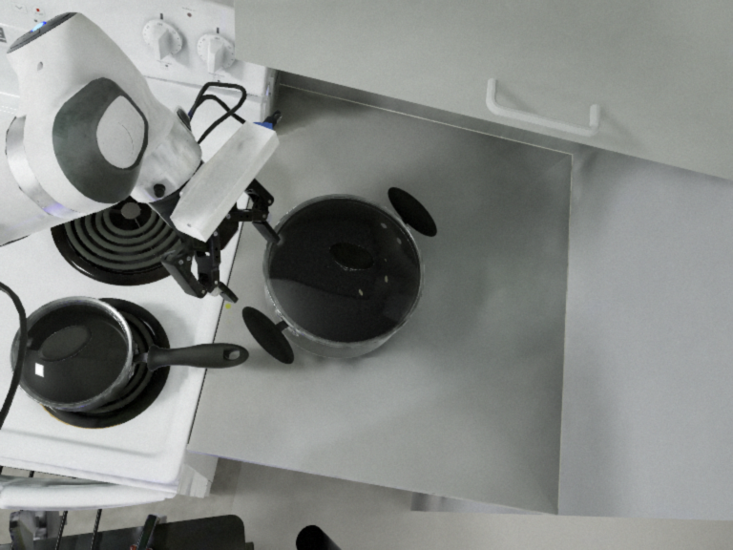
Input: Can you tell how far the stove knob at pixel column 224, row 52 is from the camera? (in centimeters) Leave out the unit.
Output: 86.3
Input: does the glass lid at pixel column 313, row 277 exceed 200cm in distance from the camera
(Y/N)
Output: N
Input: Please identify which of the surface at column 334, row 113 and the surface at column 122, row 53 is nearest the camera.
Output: surface at column 122, row 53
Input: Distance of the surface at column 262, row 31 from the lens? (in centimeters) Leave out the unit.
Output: 53.9
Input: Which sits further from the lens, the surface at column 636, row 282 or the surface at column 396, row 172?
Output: surface at column 396, row 172
